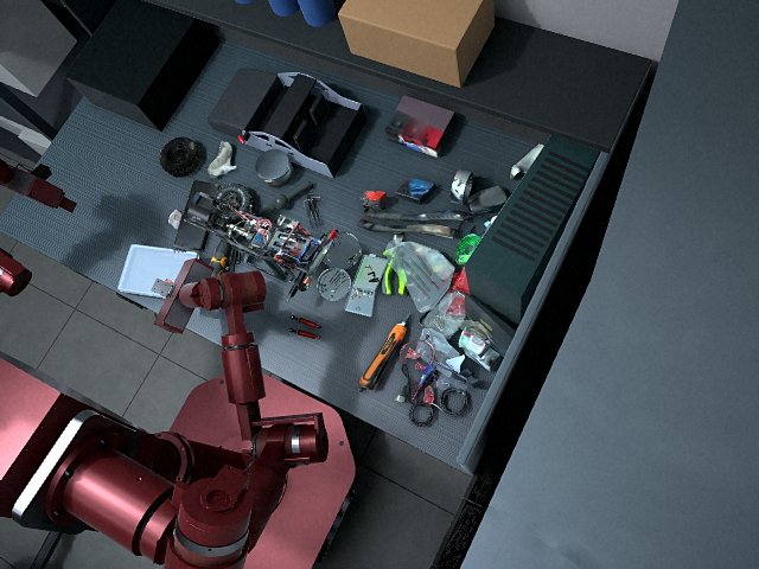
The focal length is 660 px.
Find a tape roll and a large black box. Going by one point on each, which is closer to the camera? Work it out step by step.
Tape roll: at (461, 187), depth: about 138.2 cm
Large black box: at (171, 49), depth: about 159.4 cm
Comparison: 138.2 < 159.4
Closer: tape roll
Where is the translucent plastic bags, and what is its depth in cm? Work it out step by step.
Pixel: (425, 280)
Edges: (406, 241), (441, 297)
Apparent size = sqrt((441 - 406)^2 + (297 - 241)^2) = 66 px
Actual size: about 14.3 cm
Distance = focal length * actual size / apparent size = 660 * 14.3 / 66 = 143.0 cm
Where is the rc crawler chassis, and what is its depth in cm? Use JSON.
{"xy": [278, 241], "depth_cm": 131.4}
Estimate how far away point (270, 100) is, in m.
1.584
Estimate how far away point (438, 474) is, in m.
1.981
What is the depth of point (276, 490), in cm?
102.1
